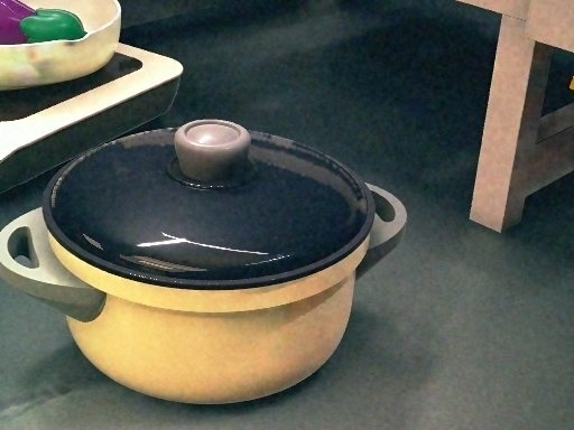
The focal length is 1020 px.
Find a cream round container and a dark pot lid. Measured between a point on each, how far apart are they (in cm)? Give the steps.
Cream round container: at (262, 360), depth ≈ 34.3 cm
Dark pot lid: at (281, 196), depth ≈ 35.2 cm
Gap across the image ≈ 5.5 cm
Depth gap = 35.2 - 34.3 = 0.9 cm
Straight-line distance = √(gap across the image² + depth gap²) = √(5.5² + 0.9²) = 5.6 cm
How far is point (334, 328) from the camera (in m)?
0.36
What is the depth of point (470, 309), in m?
0.42
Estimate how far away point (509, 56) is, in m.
0.45
